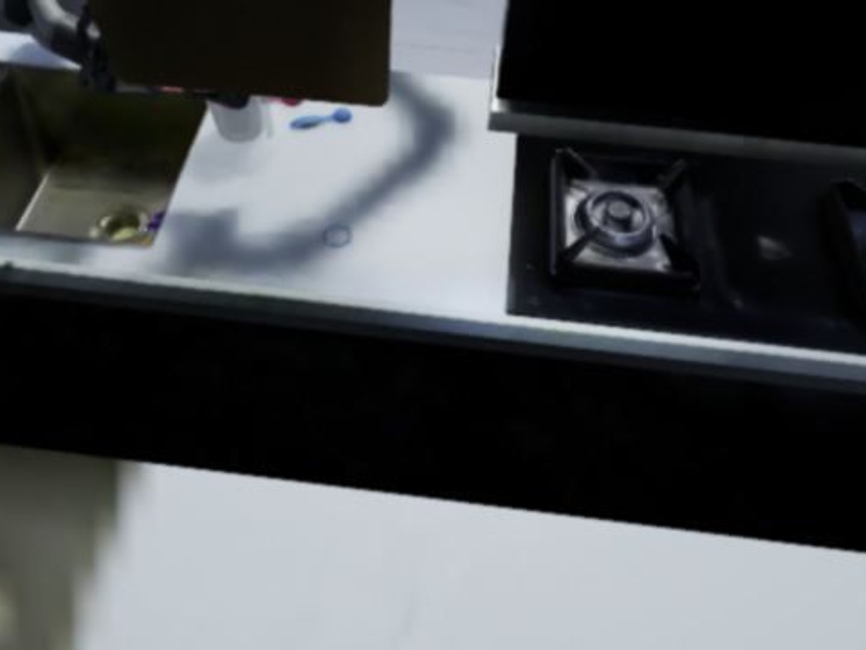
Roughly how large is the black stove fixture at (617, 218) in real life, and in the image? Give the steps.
True size ≈ 22.1 cm
Endpoints: (550, 212), (696, 227)
Size in the image = sqrt((696 - 550)^2 + (227 - 212)^2) = 147 px
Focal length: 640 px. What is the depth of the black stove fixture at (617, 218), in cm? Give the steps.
Depth = focal length * true size / size in the image = 640 * 22.1 / 147 = 96.2 cm
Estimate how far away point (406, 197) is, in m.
1.05
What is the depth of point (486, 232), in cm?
101.9
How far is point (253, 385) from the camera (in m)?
1.72
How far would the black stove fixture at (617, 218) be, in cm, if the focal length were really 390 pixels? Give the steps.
Depth = focal length * true size / size in the image = 390 * 22.1 / 147 = 58.6 cm
